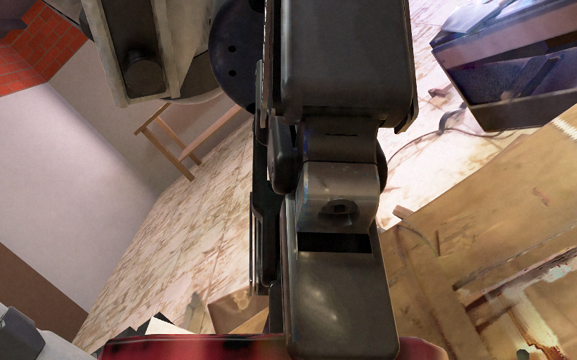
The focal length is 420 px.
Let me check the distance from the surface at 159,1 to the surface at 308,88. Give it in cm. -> 14.1cm
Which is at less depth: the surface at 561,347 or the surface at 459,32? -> the surface at 561,347
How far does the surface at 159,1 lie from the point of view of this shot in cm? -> 19.2cm
